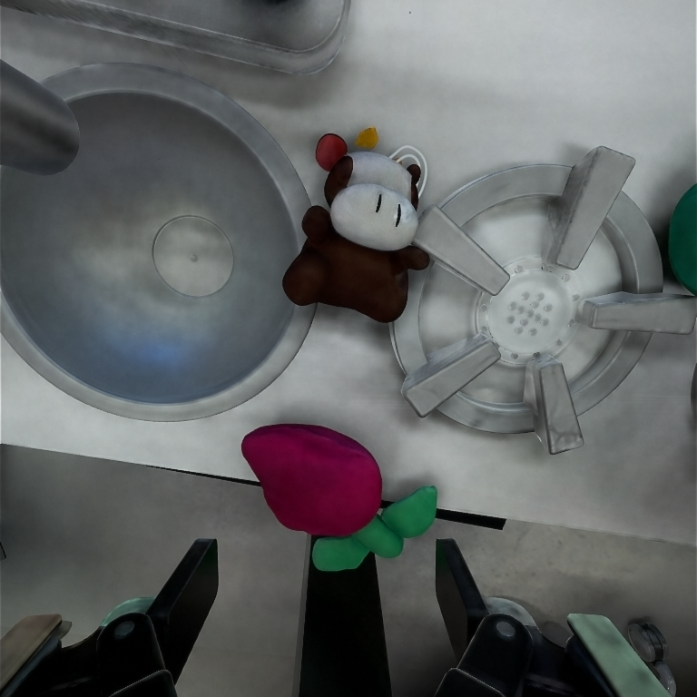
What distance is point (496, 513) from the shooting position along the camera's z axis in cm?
23.2

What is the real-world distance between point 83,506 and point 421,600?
69.1 cm

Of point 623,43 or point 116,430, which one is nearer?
point 623,43

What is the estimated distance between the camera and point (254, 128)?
0.169m

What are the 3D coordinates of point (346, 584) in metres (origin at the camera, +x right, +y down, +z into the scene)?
(-0.002, 0.258, 0.423)

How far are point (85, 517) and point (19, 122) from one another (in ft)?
2.817

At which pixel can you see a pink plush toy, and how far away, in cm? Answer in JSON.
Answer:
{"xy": [319, 457], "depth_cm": 17.7}

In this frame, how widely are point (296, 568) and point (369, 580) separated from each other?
0.407 meters

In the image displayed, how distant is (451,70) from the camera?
0.547 ft

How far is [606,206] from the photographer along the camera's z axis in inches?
6.31

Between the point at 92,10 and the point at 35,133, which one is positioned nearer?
the point at 35,133

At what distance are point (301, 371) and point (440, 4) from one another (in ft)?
0.563

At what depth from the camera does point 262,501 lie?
2.394ft

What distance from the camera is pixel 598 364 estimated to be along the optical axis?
0.657ft

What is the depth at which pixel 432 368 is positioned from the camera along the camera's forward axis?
183mm

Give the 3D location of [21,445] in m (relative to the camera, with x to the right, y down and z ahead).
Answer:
(-0.176, 0.052, 0.209)

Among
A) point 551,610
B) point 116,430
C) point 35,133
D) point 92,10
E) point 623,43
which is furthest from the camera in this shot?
point 551,610

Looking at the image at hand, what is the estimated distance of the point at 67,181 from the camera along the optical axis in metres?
0.201
